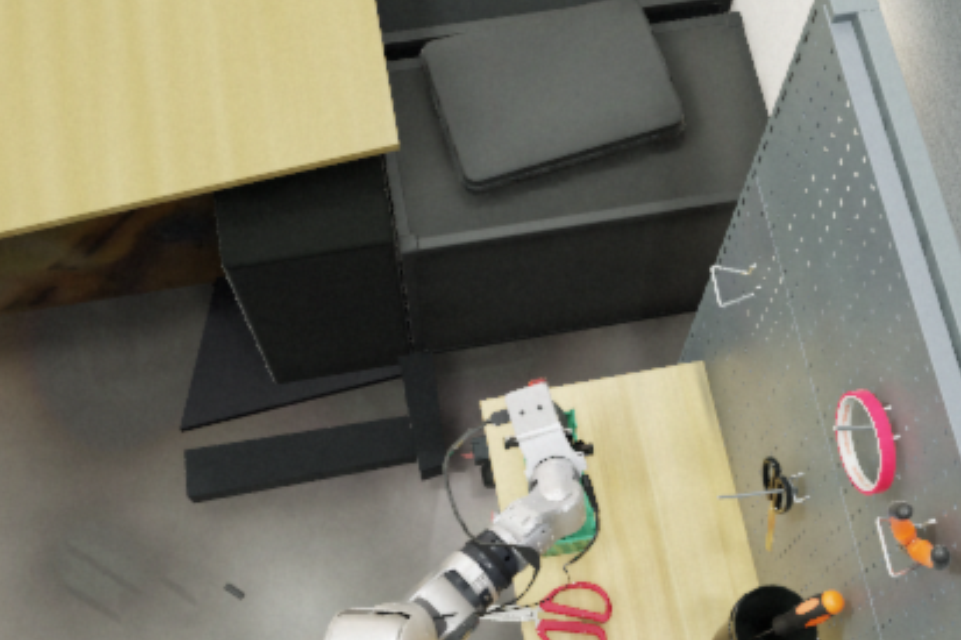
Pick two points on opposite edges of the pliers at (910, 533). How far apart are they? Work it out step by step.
Physical size: about 5.6 cm
Endpoints: (888, 507), (941, 569)
Apparent size = sqrt((941 - 888)^2 + (569 - 507)^2) = 82 px
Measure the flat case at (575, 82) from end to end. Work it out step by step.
Physical size: about 34.5 cm
Endpoints: (440, 122), (662, 57)
Apparent size = sqrt((662 - 440)^2 + (122 - 57)^2) = 231 px
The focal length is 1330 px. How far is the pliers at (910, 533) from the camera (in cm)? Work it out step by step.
Distance from the camera = focal length * physical size / apparent size = 1330 * 5.6 / 82 = 90.8 cm
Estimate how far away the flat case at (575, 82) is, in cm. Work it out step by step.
Distance from the camera = focal length * physical size / apparent size = 1330 * 34.5 / 231 = 198.6 cm
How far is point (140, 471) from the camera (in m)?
2.27
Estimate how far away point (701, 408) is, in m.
1.71
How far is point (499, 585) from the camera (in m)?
1.38
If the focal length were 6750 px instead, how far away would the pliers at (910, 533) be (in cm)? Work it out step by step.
Distance from the camera = focal length * physical size / apparent size = 6750 * 5.6 / 82 = 461.0 cm
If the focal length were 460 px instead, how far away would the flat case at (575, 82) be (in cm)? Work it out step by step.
Distance from the camera = focal length * physical size / apparent size = 460 * 34.5 / 231 = 68.7 cm
